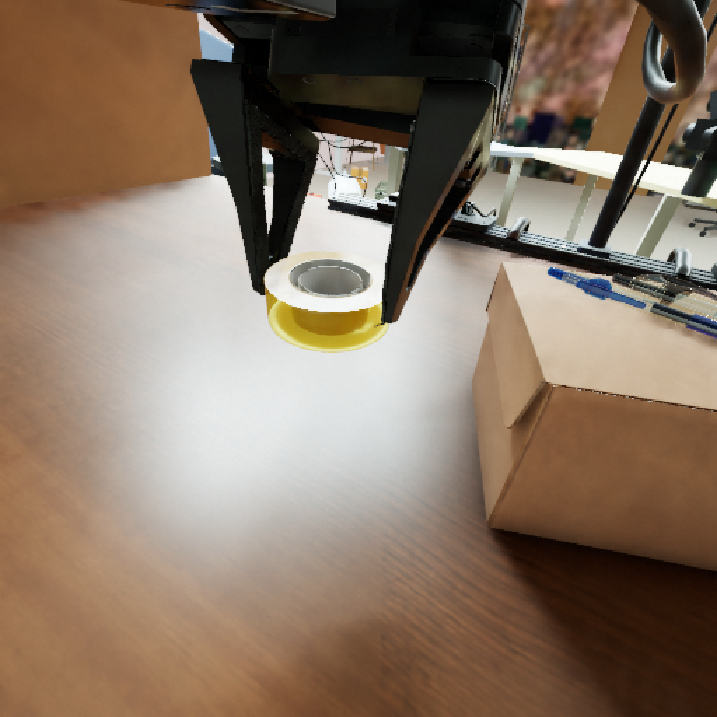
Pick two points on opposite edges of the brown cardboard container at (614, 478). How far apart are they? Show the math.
True size ~ 12.7 cm
Edge pixels: (580, 544), (626, 308)
Size in the image = sqrt((626 - 580)**2 + (544 - 308)**2) = 240 px
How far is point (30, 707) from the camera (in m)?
0.139
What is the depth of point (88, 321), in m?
0.352
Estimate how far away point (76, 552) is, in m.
0.185
